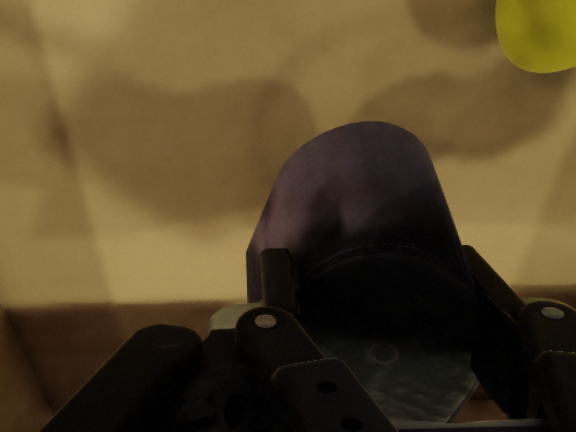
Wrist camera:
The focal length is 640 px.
- ok so the surface at 565,266 and the surface at 420,354, which one is further away from the camera in this shot
= surface at 565,266
- From this vantage point, how far off is the surface at 6,198, in cm? Leave out the unit.
= 23.1
- What's the distance to the surface at 375,174 from the camera position, in cm? Leave out the unit.
= 16.1
- What is the Euclidean distance between the surface at 375,174 and the surface at 6,198, in cm? Leave out the unit.
= 14.5
- What's the z-distance of the surface at 1,338 from the camera, in cm? Leave out the unit.
= 27.0
- Let me know the depth of the surface at 195,268. I need it in cm. Leave out the unit.
= 26.4
- Estimate the distance from the camera to the surface at 156,179. I need it in cm. Leave out the unit.
= 23.0
- Let me check the distance from the surface at 1,338 to the surface at 565,266. I need it in cm. Leave out the unit.
= 24.6
